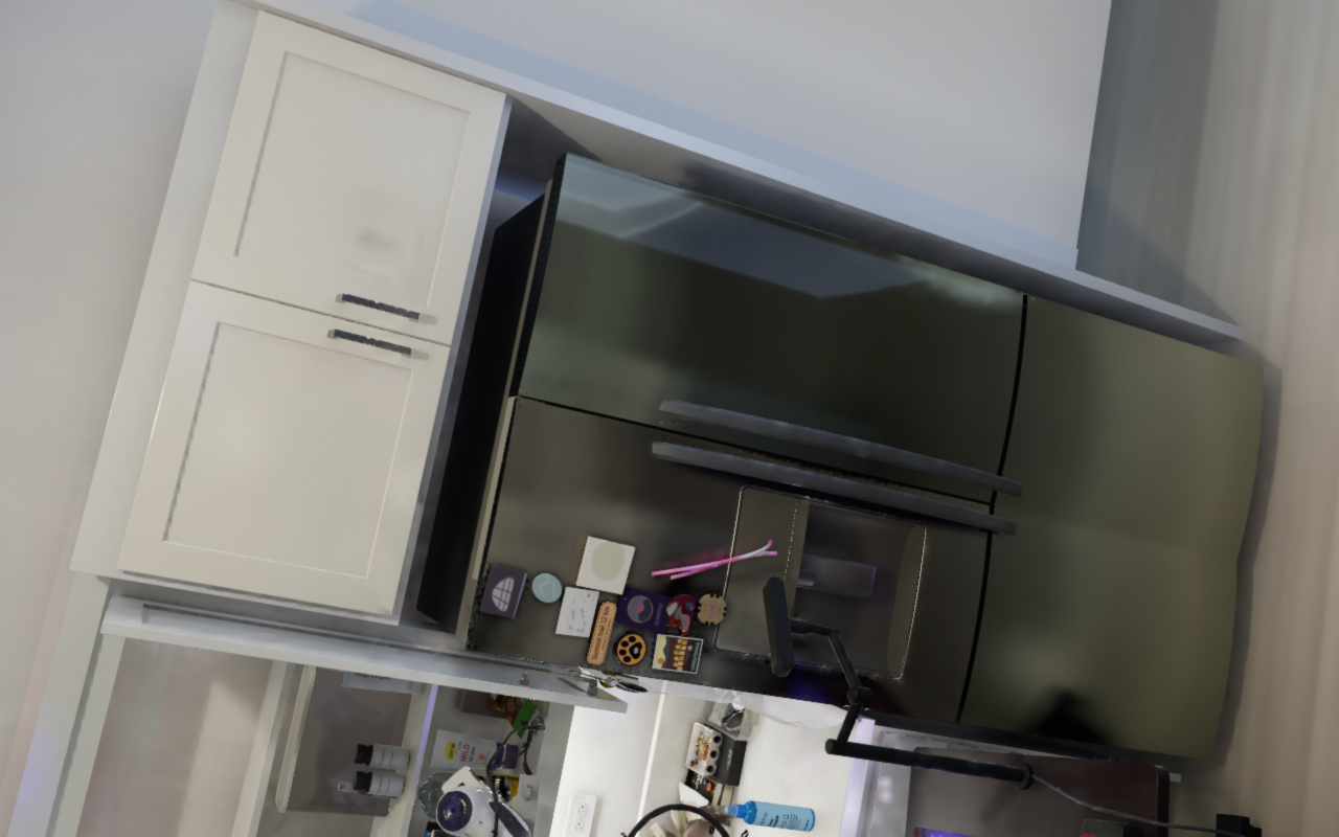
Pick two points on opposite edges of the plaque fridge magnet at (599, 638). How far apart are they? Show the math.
Actual span ≈ 11.4 cm
Opposite edges: (593, 664), (609, 601)
Span in pixels = √((609 − 593)² + (664 − 601)²) = 65 px
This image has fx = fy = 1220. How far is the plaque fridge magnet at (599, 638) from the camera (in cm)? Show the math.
Distance from the camera = focal length × actual span / span in pixels = 1220 × 11.4 / 65 = 214.0 cm
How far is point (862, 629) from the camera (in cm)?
245.7
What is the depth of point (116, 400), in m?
2.03
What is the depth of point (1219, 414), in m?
2.73
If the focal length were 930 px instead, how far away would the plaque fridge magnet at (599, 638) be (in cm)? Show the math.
Distance from the camera = focal length × actual span / span in pixels = 930 × 11.4 / 65 = 163.1 cm
